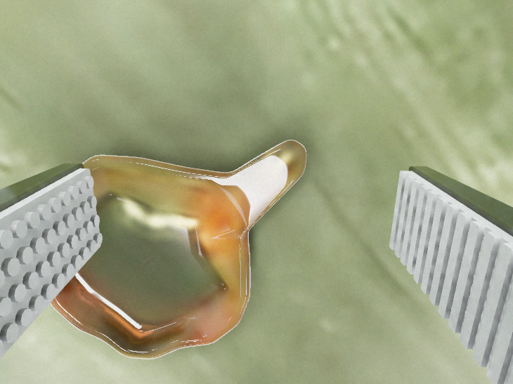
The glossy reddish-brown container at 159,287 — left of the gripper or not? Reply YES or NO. YES.
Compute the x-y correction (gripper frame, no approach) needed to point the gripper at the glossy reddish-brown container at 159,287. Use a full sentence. The sideways and vertical offset from the gripper's axis to the glossy reddish-brown container at 159,287 is 3.5 cm left and 4.3 cm down.
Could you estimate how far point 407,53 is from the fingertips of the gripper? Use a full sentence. The Euclidean distance from the gripper fingertips to point 407,53 is 8.7 cm.
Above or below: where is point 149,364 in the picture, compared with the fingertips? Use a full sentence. In the picture, point 149,364 is below the fingertips.
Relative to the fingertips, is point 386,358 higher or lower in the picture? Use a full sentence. In the picture, point 386,358 appears lower than the fingertips.
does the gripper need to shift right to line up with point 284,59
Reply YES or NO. YES.
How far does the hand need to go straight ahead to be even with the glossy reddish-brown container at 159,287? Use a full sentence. The along-axis distance from the fingertips to the glossy reddish-brown container at 159,287 works out to 2.0 cm.
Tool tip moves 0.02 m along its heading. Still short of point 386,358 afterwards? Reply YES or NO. YES.
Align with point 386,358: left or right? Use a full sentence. Relative to the end effector, point 386,358 falls on the right.
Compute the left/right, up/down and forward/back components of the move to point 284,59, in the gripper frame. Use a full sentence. Using the gripper's own axes, the move from the fingertips to point 284,59 is 1.3 cm right, 3.8 cm up and 4.5 cm forward.
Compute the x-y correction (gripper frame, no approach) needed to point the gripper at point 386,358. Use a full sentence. In the end effector's frame, pointing the fingers straight at point 386,358 calls for a shift of 6.1 cm right and 9.2 cm down.
